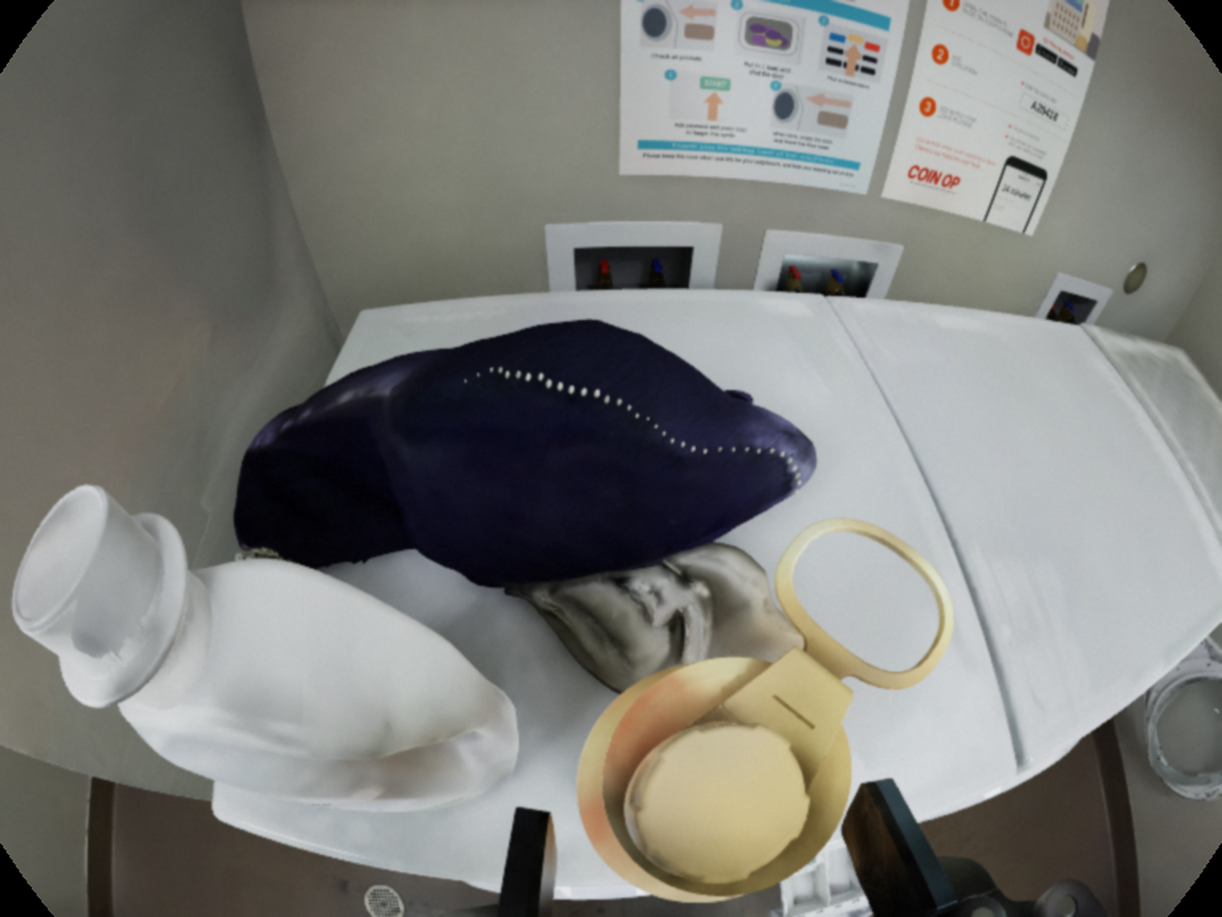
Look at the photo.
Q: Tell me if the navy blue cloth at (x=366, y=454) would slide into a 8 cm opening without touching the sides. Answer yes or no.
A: No
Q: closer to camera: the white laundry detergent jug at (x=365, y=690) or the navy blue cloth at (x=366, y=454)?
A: The white laundry detergent jug is in front.
